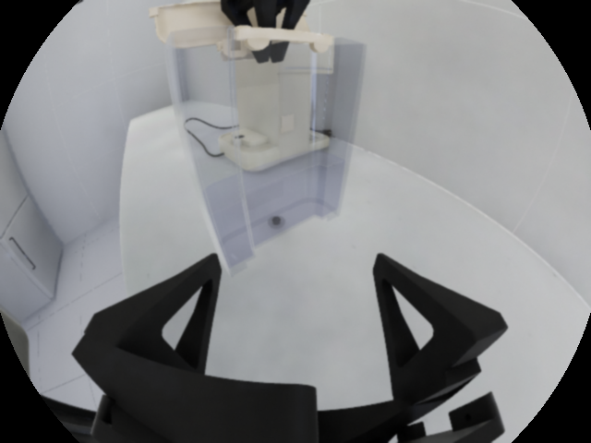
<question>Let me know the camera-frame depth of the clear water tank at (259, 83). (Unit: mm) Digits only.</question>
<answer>139</answer>
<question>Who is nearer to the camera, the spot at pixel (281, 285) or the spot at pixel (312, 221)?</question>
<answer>spot at pixel (281, 285)</answer>
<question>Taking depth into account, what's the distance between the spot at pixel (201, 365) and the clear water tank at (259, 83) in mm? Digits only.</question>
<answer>188</answer>
